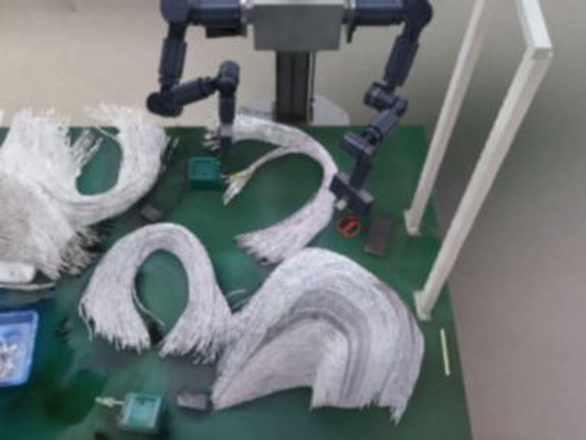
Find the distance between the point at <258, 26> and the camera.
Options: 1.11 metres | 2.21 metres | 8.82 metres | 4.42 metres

2.21 metres

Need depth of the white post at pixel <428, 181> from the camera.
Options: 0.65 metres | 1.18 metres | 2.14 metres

2.14 metres

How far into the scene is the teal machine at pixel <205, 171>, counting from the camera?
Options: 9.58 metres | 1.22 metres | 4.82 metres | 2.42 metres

2.42 metres

